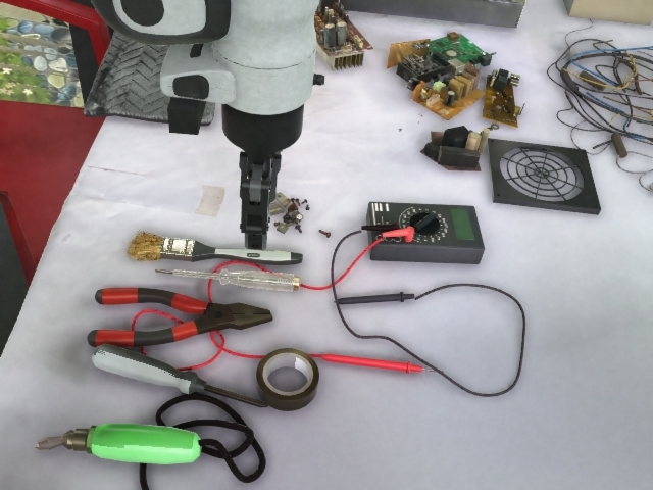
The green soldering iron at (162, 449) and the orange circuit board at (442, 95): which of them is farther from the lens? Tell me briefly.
That would be the orange circuit board.
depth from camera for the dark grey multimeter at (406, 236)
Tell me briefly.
Its depth is about 837 mm.
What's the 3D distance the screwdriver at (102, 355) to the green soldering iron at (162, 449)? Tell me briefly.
Somewhere around 124 mm.
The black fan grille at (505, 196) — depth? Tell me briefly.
About 941 mm from the camera.
